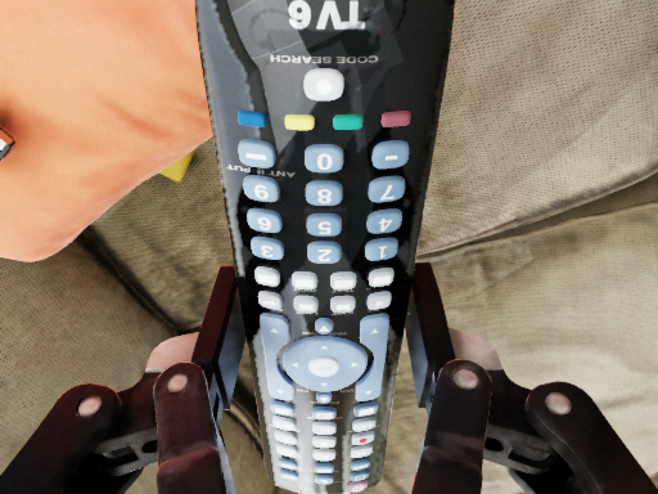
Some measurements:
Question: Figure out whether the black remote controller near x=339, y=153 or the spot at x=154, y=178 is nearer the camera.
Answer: the black remote controller near x=339, y=153

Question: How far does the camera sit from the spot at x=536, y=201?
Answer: 0.447 meters

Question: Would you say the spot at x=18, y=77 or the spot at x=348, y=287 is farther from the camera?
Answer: the spot at x=18, y=77

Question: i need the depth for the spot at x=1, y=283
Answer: 0.413 meters

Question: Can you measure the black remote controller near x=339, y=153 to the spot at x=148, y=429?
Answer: 0.073 meters

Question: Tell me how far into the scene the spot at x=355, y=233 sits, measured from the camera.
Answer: 0.113 meters

